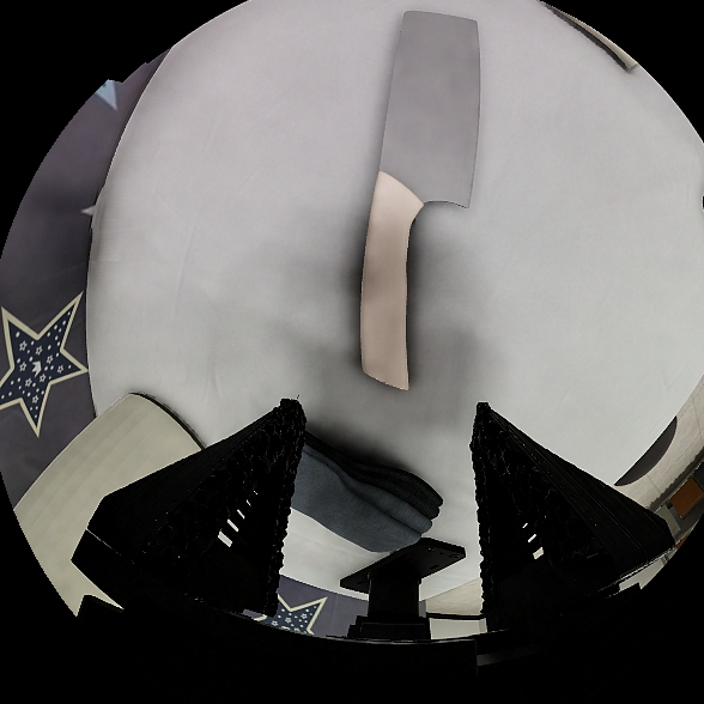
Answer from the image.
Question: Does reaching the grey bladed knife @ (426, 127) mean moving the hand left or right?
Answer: Right.

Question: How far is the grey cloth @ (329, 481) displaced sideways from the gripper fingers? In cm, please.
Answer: Left 4.0 centimetres.

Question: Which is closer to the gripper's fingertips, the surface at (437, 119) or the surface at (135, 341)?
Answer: The surface at (437, 119).

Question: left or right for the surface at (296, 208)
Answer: Left.

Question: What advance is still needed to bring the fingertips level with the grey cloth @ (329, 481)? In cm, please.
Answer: 2.6 centimetres.

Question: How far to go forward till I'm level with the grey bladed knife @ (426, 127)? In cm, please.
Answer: 7.8 centimetres.

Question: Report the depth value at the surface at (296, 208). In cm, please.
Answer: 12.8 centimetres.

